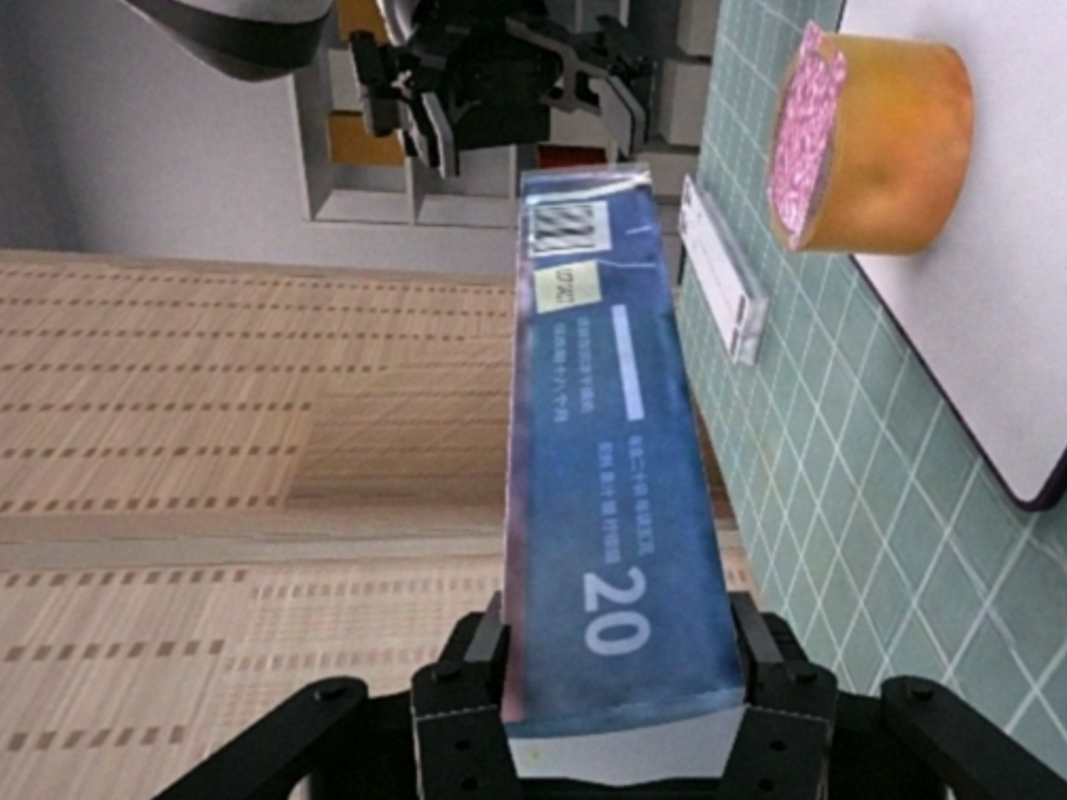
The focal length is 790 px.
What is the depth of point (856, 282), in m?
0.44
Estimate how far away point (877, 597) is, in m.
0.41
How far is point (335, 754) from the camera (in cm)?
12.7
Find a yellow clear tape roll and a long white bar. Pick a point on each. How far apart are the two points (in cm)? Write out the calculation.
Yellow clear tape roll: pixel (911, 132), depth ~ 31.5 cm
Long white bar: pixel (727, 261), depth ~ 64.6 cm
Difference across the image ~ 3.3 cm
Depth difference = 64.6 - 31.5 = 33.1 cm
Total distance = sqrt(difference across the image**2 + depth difference**2) = sqrt(3.3**2 + 33.1**2) = 33.3 cm
